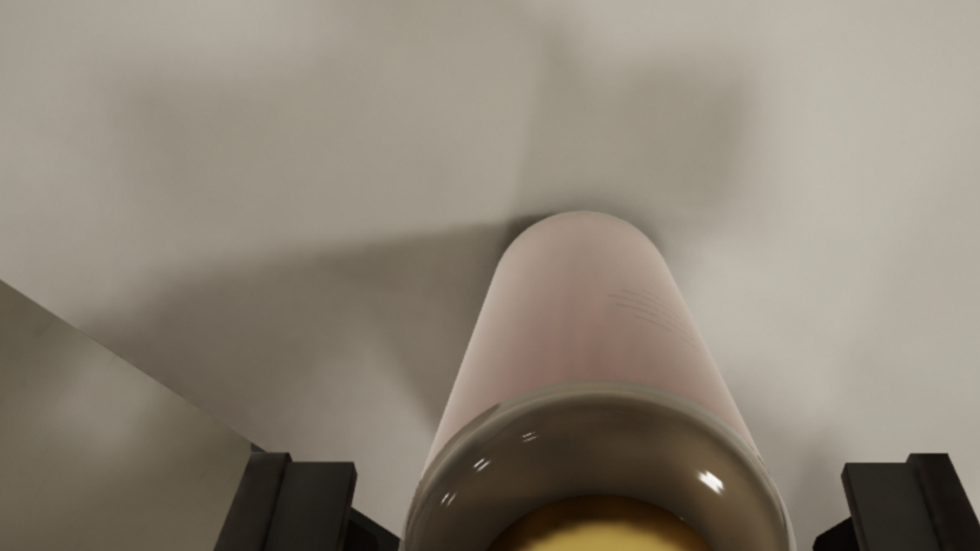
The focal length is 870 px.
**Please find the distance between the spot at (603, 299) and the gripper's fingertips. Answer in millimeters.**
approx. 24 mm

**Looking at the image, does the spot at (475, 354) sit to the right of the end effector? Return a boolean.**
false

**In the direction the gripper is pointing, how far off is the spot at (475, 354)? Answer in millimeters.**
approx. 16 mm

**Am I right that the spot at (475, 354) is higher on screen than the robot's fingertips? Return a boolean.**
true

